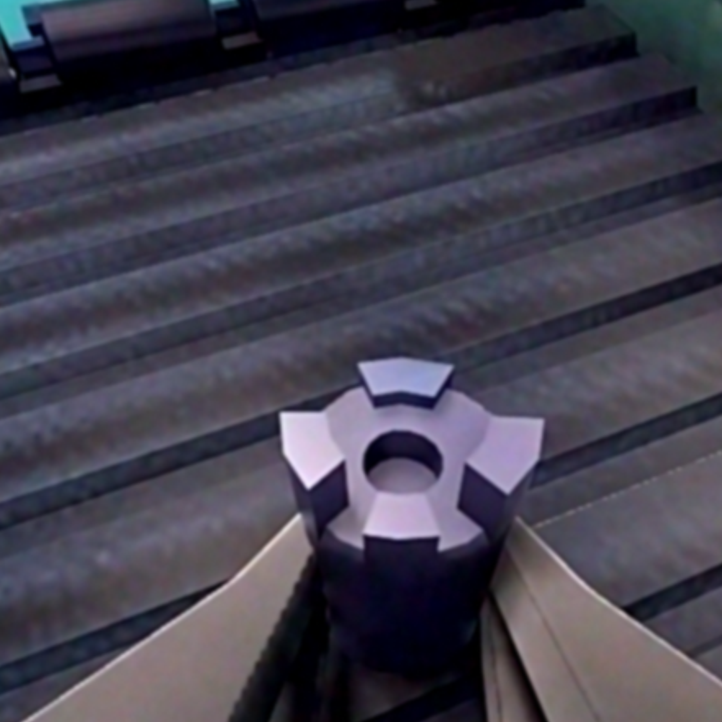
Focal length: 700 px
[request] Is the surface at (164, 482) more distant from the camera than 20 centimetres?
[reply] No.
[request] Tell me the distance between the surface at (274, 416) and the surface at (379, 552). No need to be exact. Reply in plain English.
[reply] The Euclidean distance from the surface at (274, 416) to the surface at (379, 552) measures 8 centimetres.
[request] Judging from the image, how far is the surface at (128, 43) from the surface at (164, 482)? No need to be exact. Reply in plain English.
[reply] The Euclidean distance from the surface at (128, 43) to the surface at (164, 482) measures 15 centimetres.
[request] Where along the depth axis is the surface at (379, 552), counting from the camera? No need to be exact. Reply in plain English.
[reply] The distance from the camera to the surface at (379, 552) is 8 centimetres.
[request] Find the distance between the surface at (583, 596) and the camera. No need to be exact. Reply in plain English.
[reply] From the viewpoint of this photo, the surface at (583, 596) is 7 centimetres away.
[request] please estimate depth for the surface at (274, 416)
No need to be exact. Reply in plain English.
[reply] As far as I can tell, the surface at (274, 416) is 16 centimetres from the camera.
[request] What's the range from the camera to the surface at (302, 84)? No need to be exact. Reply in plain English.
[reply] In this image, the depth of the surface at (302, 84) is roughly 24 centimetres.
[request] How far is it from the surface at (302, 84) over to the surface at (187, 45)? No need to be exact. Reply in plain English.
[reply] From the surface at (302, 84) to the surface at (187, 45) it is 4 centimetres.
